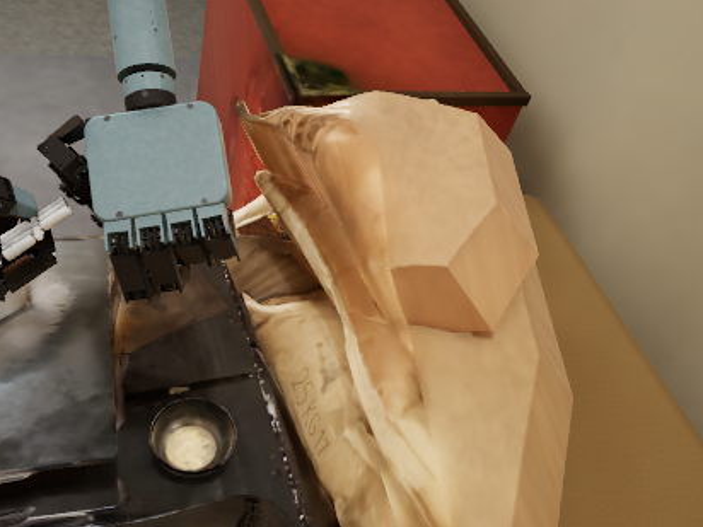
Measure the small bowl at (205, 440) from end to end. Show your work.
Real span ≈ 10.2 cm
Endpoints: (162, 467), (221, 407)
Span in pixels = √((221 − 162)² + (467 − 407)²) = 84 px
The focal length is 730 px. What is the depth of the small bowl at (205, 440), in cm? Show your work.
Depth = focal length × real span ÷ span in pixels = 730 × 10.2 ÷ 84 = 88.6 cm
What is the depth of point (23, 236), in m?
0.61
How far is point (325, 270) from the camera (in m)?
0.99
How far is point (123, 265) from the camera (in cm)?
59.3
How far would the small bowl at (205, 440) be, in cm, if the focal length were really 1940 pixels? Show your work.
Depth = focal length × real span ÷ span in pixels = 1940 × 10.2 ÷ 84 = 235.6 cm
